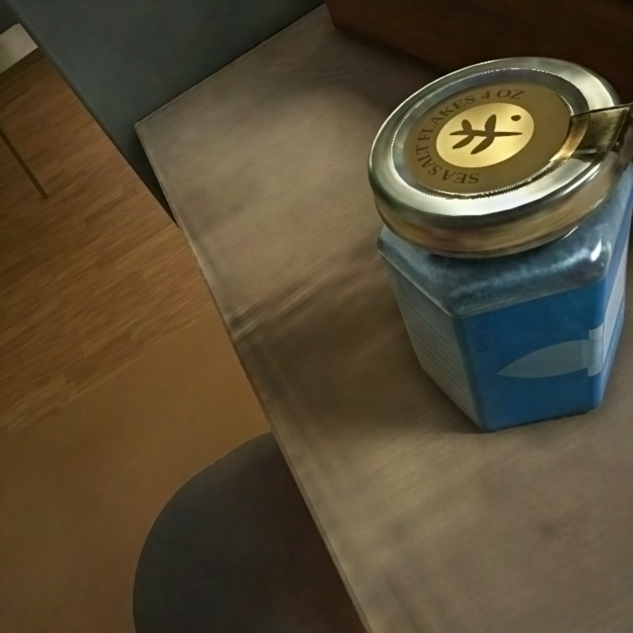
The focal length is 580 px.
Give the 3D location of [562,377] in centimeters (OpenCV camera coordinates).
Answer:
(5.9, 1.5, 13.9)

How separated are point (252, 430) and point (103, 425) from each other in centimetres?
44.6

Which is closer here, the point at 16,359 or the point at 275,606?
the point at 275,606

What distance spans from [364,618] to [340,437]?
51 millimetres

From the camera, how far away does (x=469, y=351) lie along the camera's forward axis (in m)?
0.128

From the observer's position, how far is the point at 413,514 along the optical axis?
0.511 feet

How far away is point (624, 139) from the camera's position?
0.097m

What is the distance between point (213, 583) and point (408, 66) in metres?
0.522

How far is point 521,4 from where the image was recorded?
196 mm

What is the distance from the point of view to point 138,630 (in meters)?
0.594

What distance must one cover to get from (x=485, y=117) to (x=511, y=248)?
3.1cm

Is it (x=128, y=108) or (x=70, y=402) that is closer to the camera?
(x=128, y=108)

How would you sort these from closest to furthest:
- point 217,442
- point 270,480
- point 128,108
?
point 128,108
point 270,480
point 217,442

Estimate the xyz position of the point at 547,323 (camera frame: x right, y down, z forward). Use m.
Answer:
(0.048, 0.001, 0.121)

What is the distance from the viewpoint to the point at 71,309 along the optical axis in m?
1.844

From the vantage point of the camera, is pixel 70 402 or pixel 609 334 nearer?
pixel 609 334

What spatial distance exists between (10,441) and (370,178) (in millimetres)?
1748

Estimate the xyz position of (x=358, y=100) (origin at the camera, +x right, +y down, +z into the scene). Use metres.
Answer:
(0.020, -0.104, 0.278)

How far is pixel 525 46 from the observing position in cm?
20.8

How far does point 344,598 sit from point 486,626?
1.448ft

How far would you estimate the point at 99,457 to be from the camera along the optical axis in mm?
1444

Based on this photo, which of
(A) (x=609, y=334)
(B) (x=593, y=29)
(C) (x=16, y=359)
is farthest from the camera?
(C) (x=16, y=359)

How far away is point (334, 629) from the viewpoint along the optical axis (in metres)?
0.522
